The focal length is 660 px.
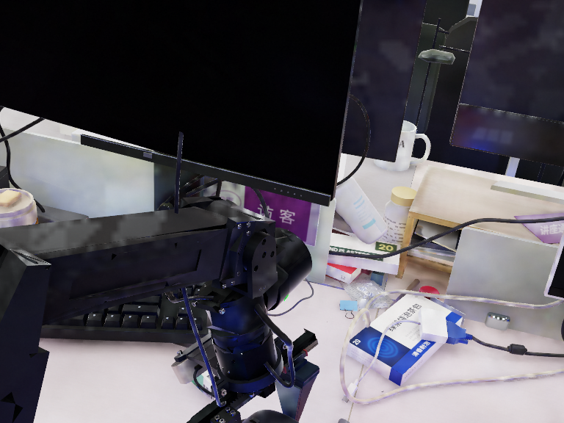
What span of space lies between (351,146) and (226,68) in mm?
358

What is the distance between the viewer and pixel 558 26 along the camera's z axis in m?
0.97

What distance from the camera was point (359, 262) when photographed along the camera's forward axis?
3.533ft

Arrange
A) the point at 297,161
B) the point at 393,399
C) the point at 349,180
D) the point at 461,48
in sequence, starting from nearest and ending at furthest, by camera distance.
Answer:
the point at 297,161 → the point at 393,399 → the point at 349,180 → the point at 461,48

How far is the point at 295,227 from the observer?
3.418 ft

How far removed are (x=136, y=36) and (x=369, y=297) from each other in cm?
52.4

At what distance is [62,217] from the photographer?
1140 mm

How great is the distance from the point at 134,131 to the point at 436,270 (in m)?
0.57

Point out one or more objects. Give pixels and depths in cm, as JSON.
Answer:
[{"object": "white adapter", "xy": [436, 330], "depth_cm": 94.9}]

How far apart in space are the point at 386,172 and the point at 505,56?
1.655ft

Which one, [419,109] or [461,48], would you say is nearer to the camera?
[419,109]

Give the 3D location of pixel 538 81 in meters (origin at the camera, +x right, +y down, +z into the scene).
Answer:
(0.400, -0.203, 1.019)

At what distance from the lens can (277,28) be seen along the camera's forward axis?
0.74 metres

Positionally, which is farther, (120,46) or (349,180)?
(349,180)

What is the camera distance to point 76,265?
0.40m

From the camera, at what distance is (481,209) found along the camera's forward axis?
108.5 centimetres

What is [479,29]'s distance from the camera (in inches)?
39.60

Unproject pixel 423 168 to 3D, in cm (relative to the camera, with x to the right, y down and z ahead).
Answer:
(32.6, -9.9, 152.0)
